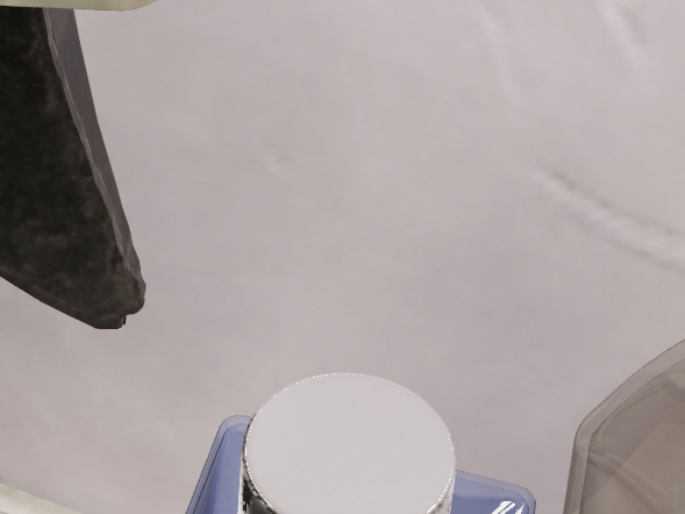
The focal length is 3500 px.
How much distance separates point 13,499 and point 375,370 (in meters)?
0.17

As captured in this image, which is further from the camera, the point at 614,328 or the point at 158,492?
the point at 158,492

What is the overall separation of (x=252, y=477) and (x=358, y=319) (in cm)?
34.5

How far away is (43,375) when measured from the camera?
3.189 feet

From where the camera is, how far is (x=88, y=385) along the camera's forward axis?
967mm

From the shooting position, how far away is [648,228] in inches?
33.21

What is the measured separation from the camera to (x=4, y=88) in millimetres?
581

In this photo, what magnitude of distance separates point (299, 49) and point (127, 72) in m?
0.05

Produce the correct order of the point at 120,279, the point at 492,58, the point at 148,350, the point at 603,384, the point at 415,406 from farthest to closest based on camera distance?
the point at 148,350
the point at 603,384
the point at 492,58
the point at 120,279
the point at 415,406

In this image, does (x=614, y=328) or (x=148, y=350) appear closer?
(x=614, y=328)

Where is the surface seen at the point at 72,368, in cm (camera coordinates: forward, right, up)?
(96.5, -7.4, -3.1)

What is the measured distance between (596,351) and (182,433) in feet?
0.46

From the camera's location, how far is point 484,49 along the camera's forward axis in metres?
0.82

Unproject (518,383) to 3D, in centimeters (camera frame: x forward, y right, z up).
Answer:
(89.9, 4.5, -3.2)

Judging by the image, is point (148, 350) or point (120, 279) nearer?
point (120, 279)

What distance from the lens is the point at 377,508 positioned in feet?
1.83

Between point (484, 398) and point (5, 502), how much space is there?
0.631 ft

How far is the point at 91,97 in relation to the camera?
592 millimetres

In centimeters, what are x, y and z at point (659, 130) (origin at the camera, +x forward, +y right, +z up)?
(82.1, 7.4, 3.0)

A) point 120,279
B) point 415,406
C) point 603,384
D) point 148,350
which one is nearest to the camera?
point 415,406

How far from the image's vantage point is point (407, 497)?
560mm

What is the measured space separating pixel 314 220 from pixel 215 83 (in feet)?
0.15

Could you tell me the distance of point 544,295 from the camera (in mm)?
873
